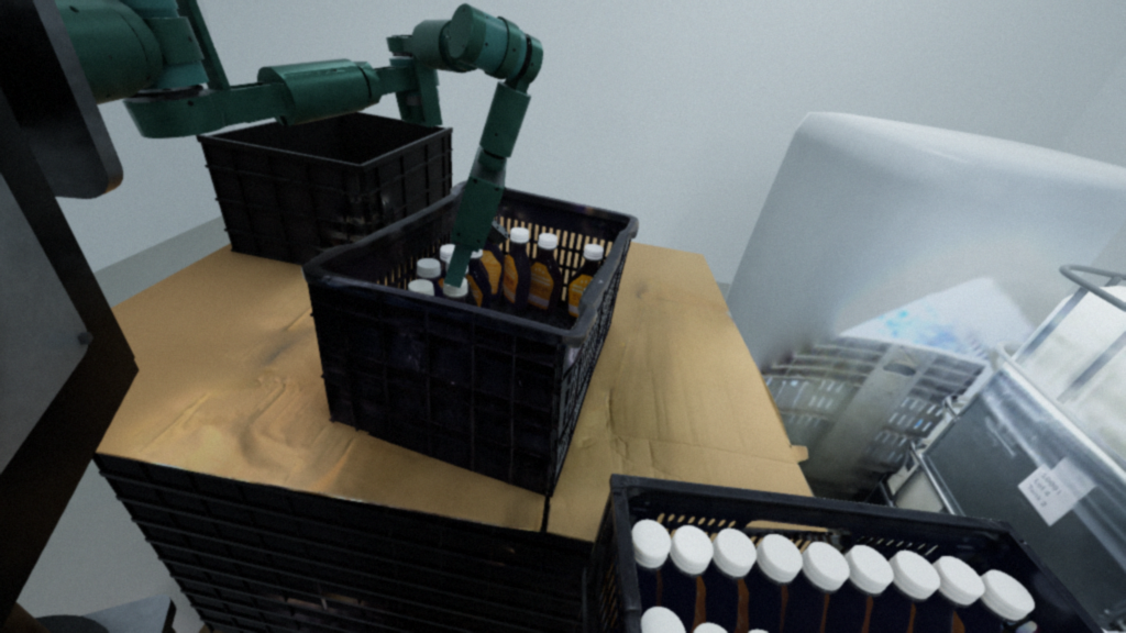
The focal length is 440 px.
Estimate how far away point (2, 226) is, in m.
0.21
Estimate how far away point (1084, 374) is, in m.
0.96
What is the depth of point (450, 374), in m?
0.53
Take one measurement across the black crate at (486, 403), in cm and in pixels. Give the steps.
Real size ≈ 41.4 cm
Edge pixels: (308, 261), (598, 359)
Size in the image = √((598 - 308)² + (359 - 261)²) = 306 px
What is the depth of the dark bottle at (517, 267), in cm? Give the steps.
Real size ≈ 17.4 cm
Edge pixels: (517, 227), (517, 309)
Size in the image = 309 - 227 = 82 px
Distance = focal length · real size / size in the image = 440 · 17.4 / 82 = 93.4 cm
